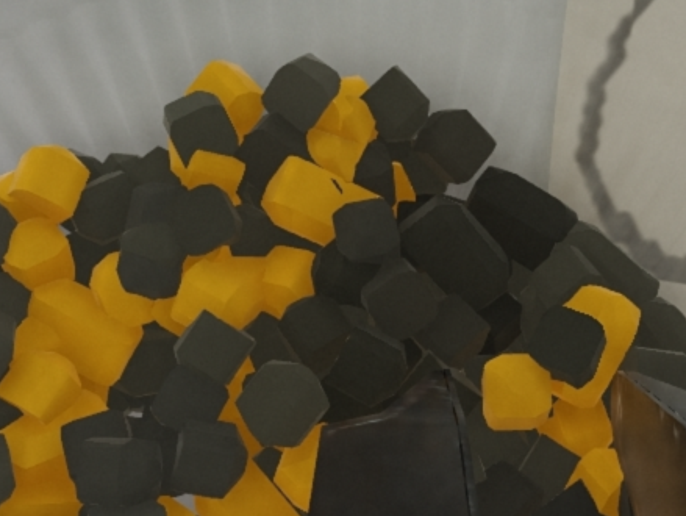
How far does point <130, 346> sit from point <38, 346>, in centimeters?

Just about 1.1 centimetres.

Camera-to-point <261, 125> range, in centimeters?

About 15.6 centimetres.

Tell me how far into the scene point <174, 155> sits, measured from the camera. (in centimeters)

About 15.9 centimetres from the camera.

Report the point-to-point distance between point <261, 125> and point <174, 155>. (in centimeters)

Straight line: 1.2 centimetres.

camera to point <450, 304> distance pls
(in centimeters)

The camera is 15.4 centimetres from point <450, 304>.

